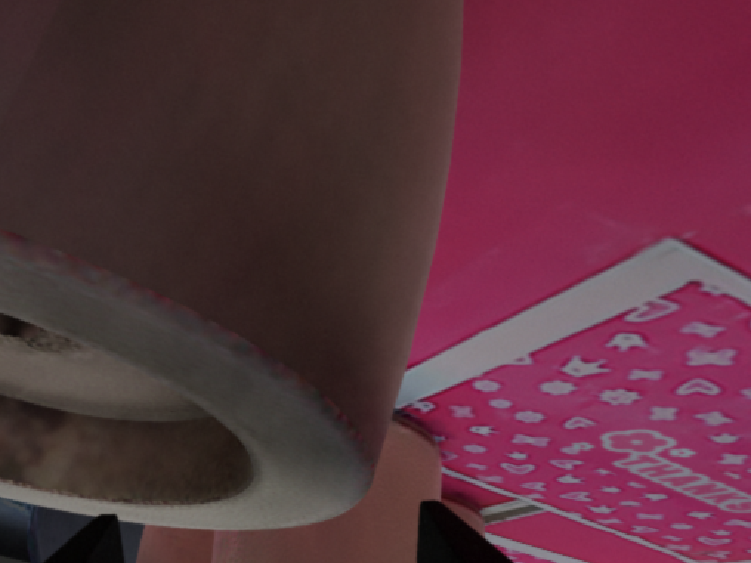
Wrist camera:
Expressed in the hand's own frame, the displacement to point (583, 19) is 8.3 cm to the right, 7.5 cm up and 10.1 cm forward.
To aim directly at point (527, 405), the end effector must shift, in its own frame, down.
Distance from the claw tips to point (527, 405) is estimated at 30.6 cm.
